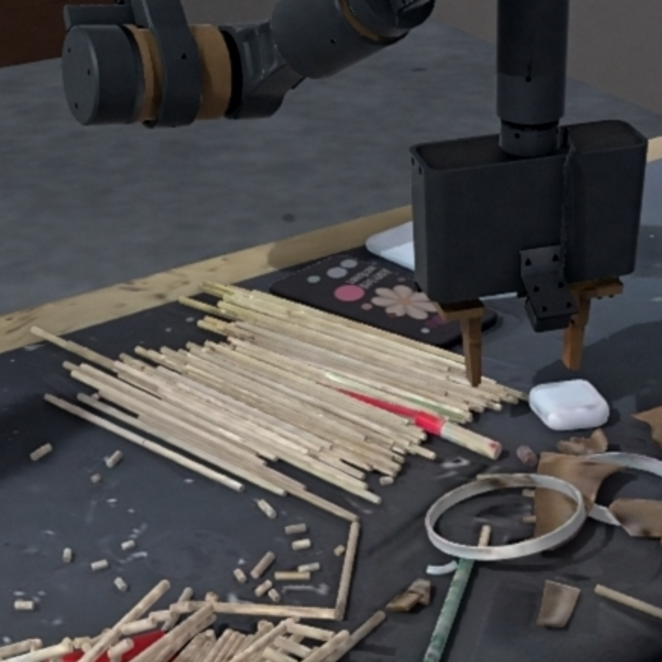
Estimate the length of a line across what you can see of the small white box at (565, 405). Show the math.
Physical size ≈ 4.9 cm
Edge pixels: (533, 409), (605, 401)
Apparent size = √((605 − 533)² + (409 − 401)²) = 72 px
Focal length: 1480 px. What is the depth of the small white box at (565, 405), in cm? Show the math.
Distance from the camera = focal length × physical size ÷ apparent size = 1480 × 4.9 ÷ 72 = 100.7 cm
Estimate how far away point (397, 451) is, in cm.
97.7
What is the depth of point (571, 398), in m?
1.002
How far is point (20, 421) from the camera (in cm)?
101.1
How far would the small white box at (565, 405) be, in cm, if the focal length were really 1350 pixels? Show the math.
Distance from the camera = focal length × physical size ÷ apparent size = 1350 × 4.9 ÷ 72 = 91.9 cm
